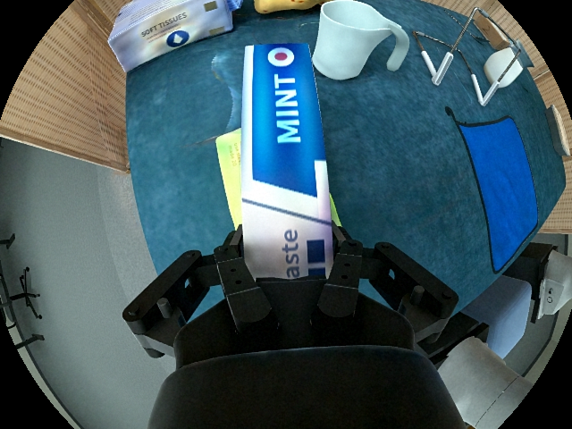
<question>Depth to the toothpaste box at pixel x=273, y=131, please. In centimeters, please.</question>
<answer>12.2cm</answer>
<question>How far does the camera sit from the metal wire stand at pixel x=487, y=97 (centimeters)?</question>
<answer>22.5cm</answer>
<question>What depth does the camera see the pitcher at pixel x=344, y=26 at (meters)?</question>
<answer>0.147m</answer>
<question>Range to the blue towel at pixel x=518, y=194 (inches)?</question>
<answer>9.8in</answer>
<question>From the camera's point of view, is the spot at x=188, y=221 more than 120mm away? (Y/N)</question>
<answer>Y</answer>
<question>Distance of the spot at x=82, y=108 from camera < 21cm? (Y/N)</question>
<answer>N</answer>
